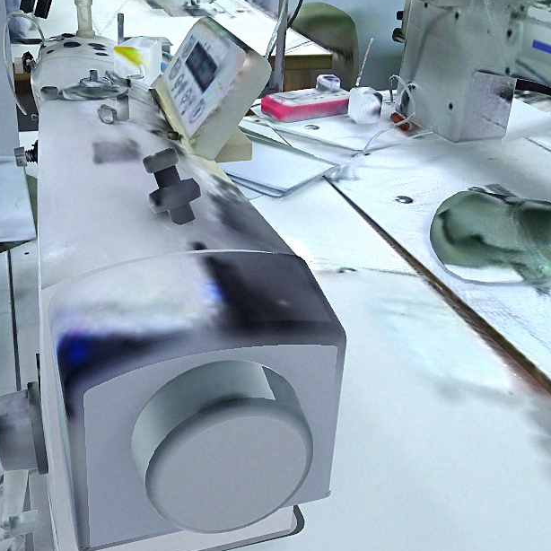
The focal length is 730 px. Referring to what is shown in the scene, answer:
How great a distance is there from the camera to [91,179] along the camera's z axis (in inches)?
16.56

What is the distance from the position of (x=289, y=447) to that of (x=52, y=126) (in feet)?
1.017

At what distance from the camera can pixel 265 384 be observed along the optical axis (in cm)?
30.1

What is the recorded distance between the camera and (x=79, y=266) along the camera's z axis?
34.2cm

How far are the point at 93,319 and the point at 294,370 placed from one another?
9.1 centimetres

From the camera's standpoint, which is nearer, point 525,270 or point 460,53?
point 525,270

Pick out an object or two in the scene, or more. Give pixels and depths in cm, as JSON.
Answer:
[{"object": "sewing machine handwheel", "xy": [203, 423], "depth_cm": 28.3}, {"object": "sewing machine dial", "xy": [20, 419], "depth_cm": 41.0}]

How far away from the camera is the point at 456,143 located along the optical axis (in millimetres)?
1208

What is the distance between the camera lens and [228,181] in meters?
0.449

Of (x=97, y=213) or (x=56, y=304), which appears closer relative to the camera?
(x=56, y=304)

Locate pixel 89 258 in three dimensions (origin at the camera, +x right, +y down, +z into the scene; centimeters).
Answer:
(-8.9, -0.8, 34.5)

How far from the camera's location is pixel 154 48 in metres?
0.602

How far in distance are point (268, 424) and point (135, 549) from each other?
0.713ft

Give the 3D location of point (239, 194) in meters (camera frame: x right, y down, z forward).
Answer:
(-0.022, -0.048, 0.434)

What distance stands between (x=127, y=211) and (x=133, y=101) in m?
0.192

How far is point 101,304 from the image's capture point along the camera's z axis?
321 mm

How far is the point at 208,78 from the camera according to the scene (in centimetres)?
47.9

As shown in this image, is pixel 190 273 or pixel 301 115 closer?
pixel 190 273
